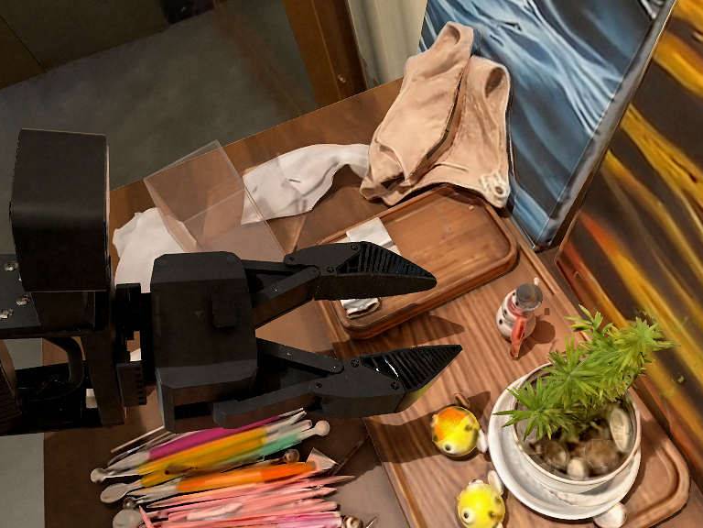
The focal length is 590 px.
At what distance from the camera does point x=667, y=10 appear?
A) 18 cm
B) 11 cm
C) 31 cm
-> C
What's the z-distance of the small snowman figurine seen at x=515, y=324 from the camera?
A) 39 cm
B) 67 cm
C) 116 cm
D) 198 cm
-> A
Does the camera see the beige cloth seen at x=469, y=119 from a shorter distance than point x=556, y=186?
A) No
B) Yes
-> A
Say the depth of the potted plant seen at x=574, y=413.
A) 66 cm
B) 34 cm
-> B
Which object has the greater depth, point x=252, y=37 or point x=527, y=120?
A) point x=252, y=37
B) point x=527, y=120
-> A
